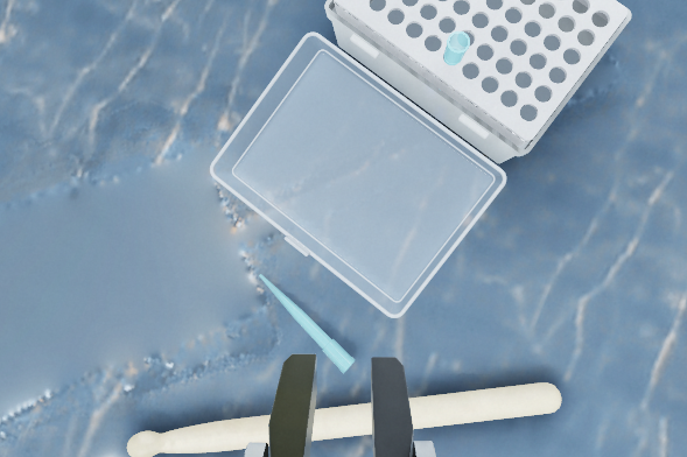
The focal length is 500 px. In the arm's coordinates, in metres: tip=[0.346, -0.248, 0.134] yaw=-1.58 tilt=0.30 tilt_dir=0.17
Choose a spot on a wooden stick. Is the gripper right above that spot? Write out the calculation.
Wooden stick: pixel (479, 401)
Where the gripper would land: (359, 319)
Gap right in the image ≈ 0.062 m
Gap up in the image ≈ -0.037 m
Image right, in the arm's axes = (cos(yaw), sin(yaw)) = (cos(-1.58), sin(-1.58)) = (-0.009, -1.000)
Image up, in the arm's axes = (-sin(yaw), cos(yaw)) = (1.000, -0.009)
Move = gap right × image right + gap up × image up = 0.062 × (-0.009, -1.000) + (-0.037) × (1.000, -0.009) = (-0.038, -0.062) m
Target = tip + move = (0.346, -0.248) + (-0.038, -0.062) = (0.308, -0.310) m
Length of the move = √((-0.038)² + (-0.062)²) = 0.073 m
Lined up (within 0.02 m)? 0.073 ≥ 0.02, so no
